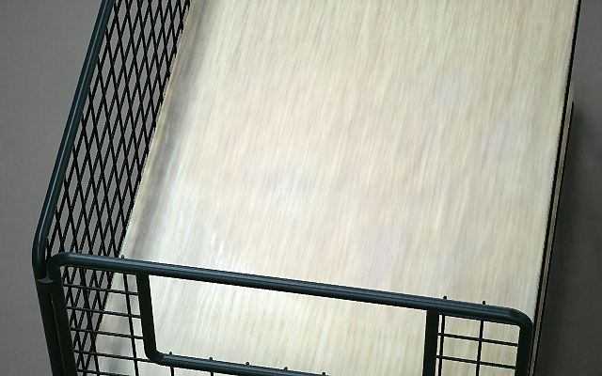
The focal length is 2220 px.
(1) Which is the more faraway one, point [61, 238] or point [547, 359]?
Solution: point [547, 359]
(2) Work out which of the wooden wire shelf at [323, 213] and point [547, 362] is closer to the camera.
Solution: the wooden wire shelf at [323, 213]
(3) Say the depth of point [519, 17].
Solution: approx. 87.3 cm
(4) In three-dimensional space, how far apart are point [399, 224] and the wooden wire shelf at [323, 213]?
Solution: approx. 2.8 cm
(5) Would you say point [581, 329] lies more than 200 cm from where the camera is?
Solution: nope
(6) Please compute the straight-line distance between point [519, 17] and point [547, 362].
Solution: approx. 17.2 cm
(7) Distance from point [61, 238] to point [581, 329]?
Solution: approx. 32.9 cm
